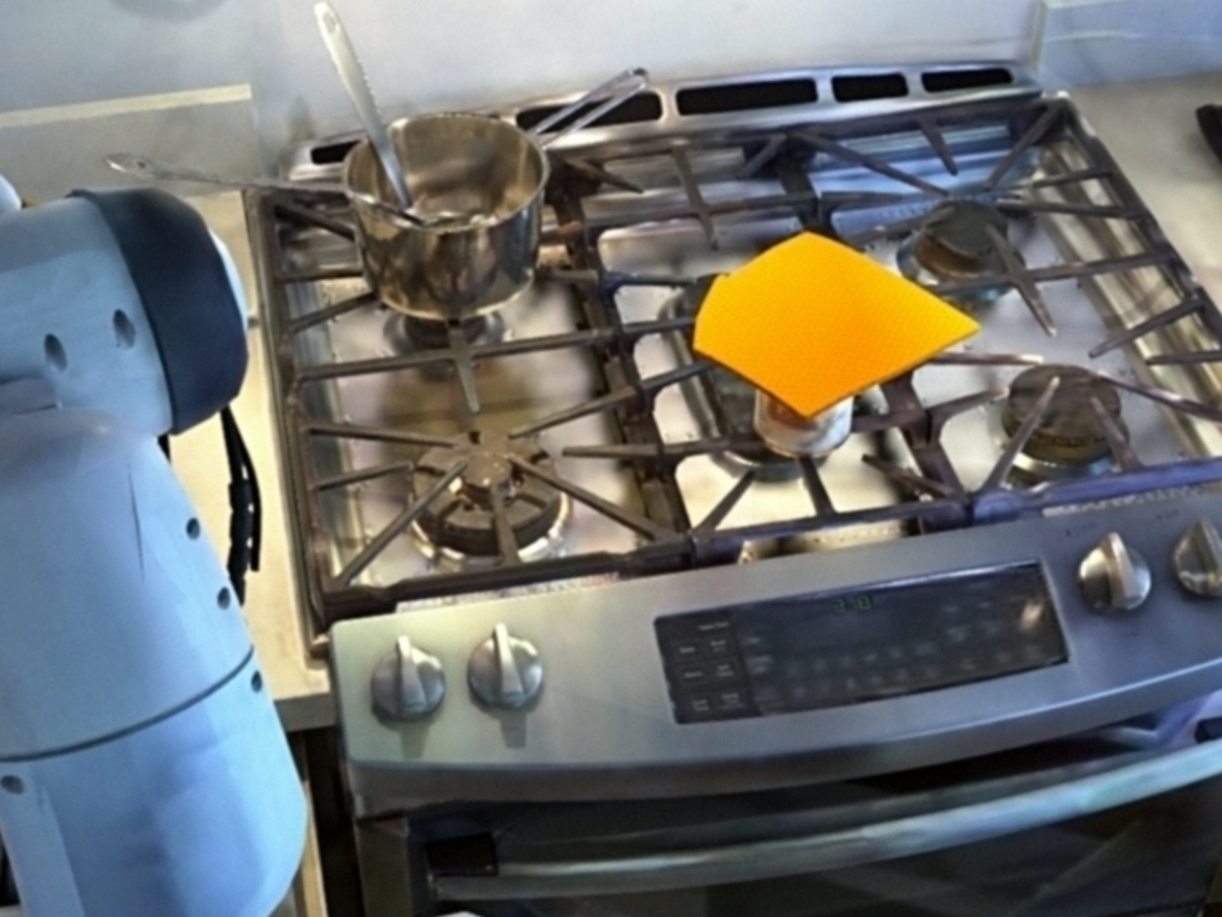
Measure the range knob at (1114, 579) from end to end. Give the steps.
True span ≈ 5.2 cm
Edge pixels: (1087, 552), (1139, 604)
Span in pixels = √((1139 - 1087)² + (604 - 552)²) = 74 px
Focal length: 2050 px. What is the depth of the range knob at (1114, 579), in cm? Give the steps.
Depth = focal length × true span / span in pixels = 2050 × 5.2 / 74 = 144.1 cm
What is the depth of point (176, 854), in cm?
72.8
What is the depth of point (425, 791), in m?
1.436
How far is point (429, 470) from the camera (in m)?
1.619
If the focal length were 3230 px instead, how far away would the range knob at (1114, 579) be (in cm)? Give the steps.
Depth = focal length × true span / span in pixels = 3230 × 5.2 / 74 = 227.0 cm
